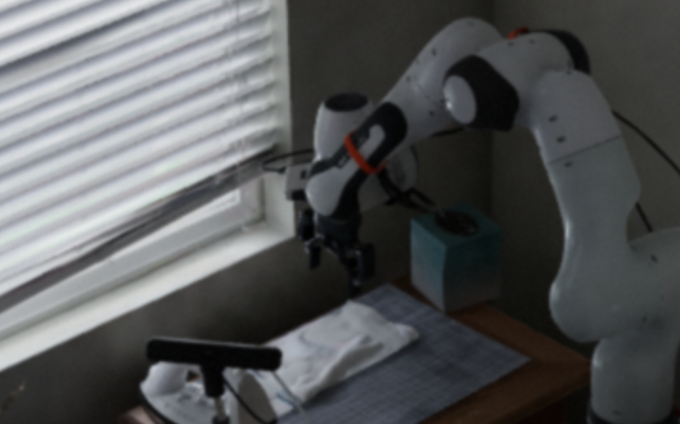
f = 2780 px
How much depth separates the point at (618, 146) from the white cloth located at (305, 368)?

About 2.4 feet.

does the camera sit more than 7 feet from the grey woven placemat located at (385, 390)
(yes/no)

Yes.

How far does the camera sit from the tissue box located at (455, 241)?

About 14.9 feet.

What's the range from the camera to the point at (232, 150)?

About 14.7 feet.

Can you tell how far the point at (12, 264) is from the camera?

About 14.0 feet.

Of the point at (411, 171) and the point at (510, 178), which lies nearer to the camera?

The point at (411, 171).

How far is the point at (247, 417) from me, looking through this camera?

About 13.9 feet.

